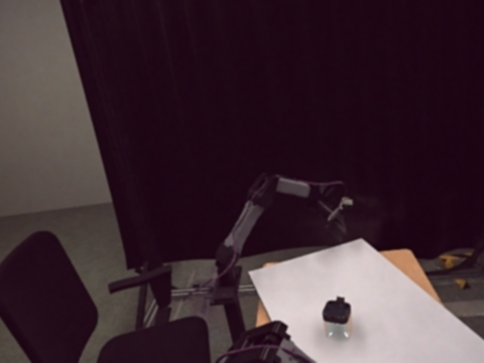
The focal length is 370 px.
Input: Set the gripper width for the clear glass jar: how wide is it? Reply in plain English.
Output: The clear glass jar is roughly 3.2 inches across.
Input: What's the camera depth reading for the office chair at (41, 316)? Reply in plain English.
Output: Looking through the camera, the office chair at (41, 316) is about 47.6 inches away.
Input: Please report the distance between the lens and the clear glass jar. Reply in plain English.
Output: In camera coordinates, the clear glass jar has a depth of 42.8 inches.
